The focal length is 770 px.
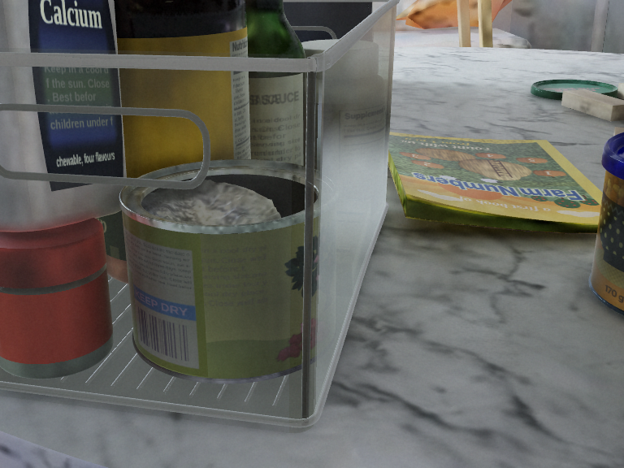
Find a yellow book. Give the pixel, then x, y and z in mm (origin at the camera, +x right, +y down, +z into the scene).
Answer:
(488,178), at (115, -36, 509)

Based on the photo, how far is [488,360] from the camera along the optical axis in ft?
1.03

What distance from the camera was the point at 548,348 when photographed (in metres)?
0.32

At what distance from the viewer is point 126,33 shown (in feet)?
1.04

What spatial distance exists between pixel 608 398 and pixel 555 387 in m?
0.02

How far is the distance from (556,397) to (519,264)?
0.12 meters

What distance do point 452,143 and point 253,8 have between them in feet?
0.83

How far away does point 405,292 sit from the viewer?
37.3cm

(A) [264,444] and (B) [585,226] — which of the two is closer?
(A) [264,444]

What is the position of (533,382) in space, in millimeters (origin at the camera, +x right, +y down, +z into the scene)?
(84, 57, 299)

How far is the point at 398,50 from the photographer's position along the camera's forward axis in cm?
114.8

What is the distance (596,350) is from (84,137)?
0.22m

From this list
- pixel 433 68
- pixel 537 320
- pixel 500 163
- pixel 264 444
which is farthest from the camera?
pixel 433 68

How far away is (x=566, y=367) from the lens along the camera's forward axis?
0.31 metres

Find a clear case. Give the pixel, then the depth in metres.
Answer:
[126, 270], 0.255 metres

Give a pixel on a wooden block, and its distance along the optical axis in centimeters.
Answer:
[608, 103], 70.8 centimeters

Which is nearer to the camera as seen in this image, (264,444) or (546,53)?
(264,444)

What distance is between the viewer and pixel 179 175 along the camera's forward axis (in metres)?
0.33

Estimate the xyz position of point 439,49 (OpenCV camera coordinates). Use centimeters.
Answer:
(19.0, -27.5, 116.0)

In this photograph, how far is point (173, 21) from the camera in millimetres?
316
